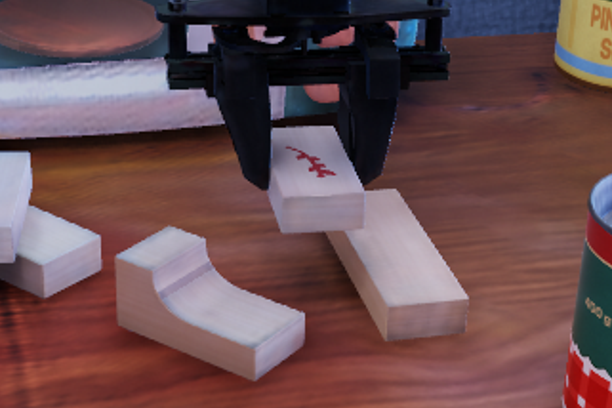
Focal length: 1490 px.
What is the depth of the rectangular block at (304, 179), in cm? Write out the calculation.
True size ≈ 3.1 cm
Endpoints: (270, 181), (358, 176)
Size in the image = √((358 - 270)² + (181 - 176)²) = 88 px
Depth = focal length · true size / size in the image = 1490 · 3.1 / 88 = 52.5 cm
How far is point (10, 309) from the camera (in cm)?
53.0
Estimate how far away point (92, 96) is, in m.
0.637
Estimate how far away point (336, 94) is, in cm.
67.0
